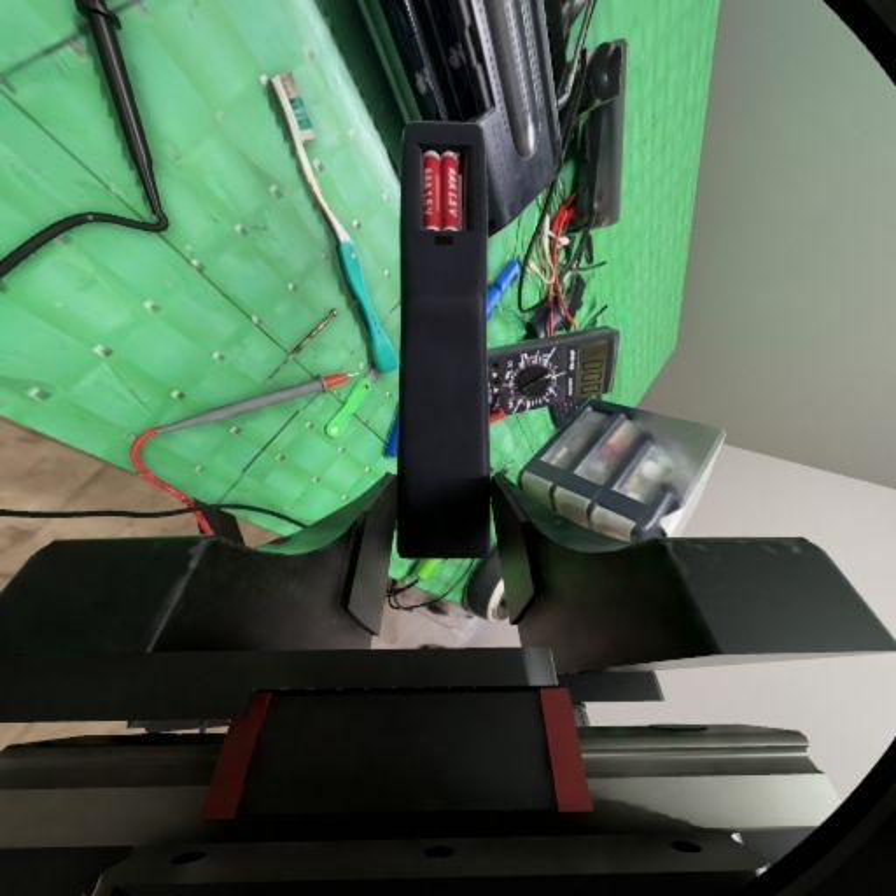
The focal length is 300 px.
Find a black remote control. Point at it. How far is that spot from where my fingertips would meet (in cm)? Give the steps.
Where the fingertips would meet: pixel (442, 472), depth: about 14.6 cm
Black remote control: pixel (433, 301), depth: about 14.8 cm
Ahead = object depth - fingertip depth = 14.8 - 14.6 = 0.2 cm
Right of the fingertips: about -0.5 cm
Down from the fingertips: about -8.2 cm
Distance = sqrt(ahead^2 + right^2 + down^2) = sqrt(0.2^2 + (-0.5)^2 + (-8.2)^2) = 8.2 cm
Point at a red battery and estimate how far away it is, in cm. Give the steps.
Location: (447, 182)
Edges: (448, 152), (448, 230)
Size in pixels = 230 - 152 = 78 px
Physical size: about 4.2 cm
Depth = focal length * physical size / size in pixels = 300 * 4.2 / 78 = 16.2 cm
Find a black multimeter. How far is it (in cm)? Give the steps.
Location: (581, 363)
Edges: (548, 336), (561, 403)
Size in pixels = sqrt((561 - 548)^2 + (403 - 336)^2) = 68 px
Physical size: about 8.7 cm
Depth = focal length * physical size / size in pixels = 300 * 8.7 / 68 = 38.4 cm
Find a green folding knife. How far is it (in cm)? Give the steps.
Location: (336, 427)
Edges: (329, 437), (374, 369)
Size in pixels = sqrt((374 - 329)^2 + (437 - 369)^2) = 82 px
Physical size: about 8.0 cm
Depth = focal length * physical size / size in pixels = 300 * 8.0 / 82 = 29.3 cm
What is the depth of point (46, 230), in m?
0.155
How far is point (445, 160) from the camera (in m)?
0.156
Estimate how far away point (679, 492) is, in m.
0.445
